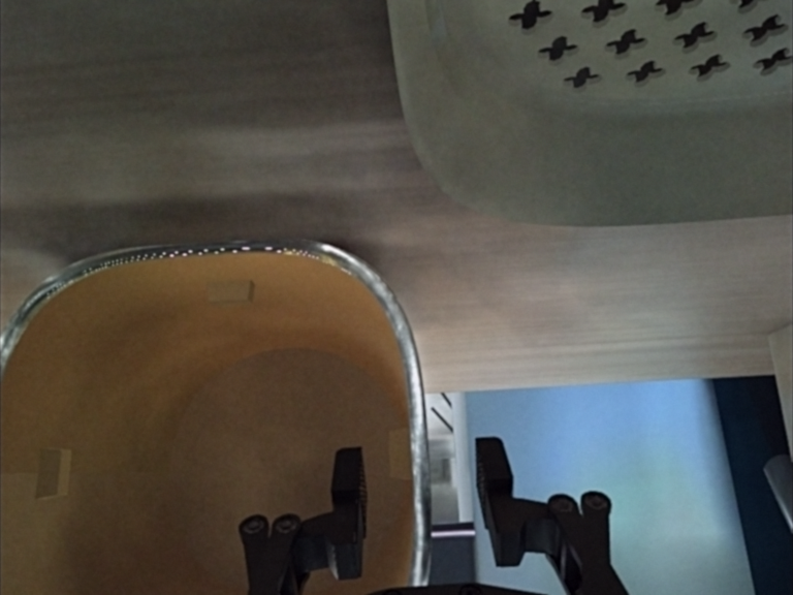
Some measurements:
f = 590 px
Check the wrist cam and decide if the hand goes up or down to aim at pixel (413, 281). Return JSON. -> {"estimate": "up"}
Check the wrist cam and decide if the hand goes up or down to aim at pixel (128, 158). Return JSON. -> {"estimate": "up"}
Check the wrist cam and decide if the hand goes up or down to aim at pixel (313, 179). Return JSON. -> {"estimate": "up"}
Tell me how much farther the gripper must advance to line up with pixel (413, 281). In millimetres, please. Return JSON. -> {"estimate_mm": 88}
Does the end effector need a leftward or rightward shift to align with pixel (128, 158)? Return JSON. -> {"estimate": "left"}
How far across, left or right, is pixel (313, 179) from the jaws? In millimetres, please. Return JSON. Count right as positive. -> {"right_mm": -29}
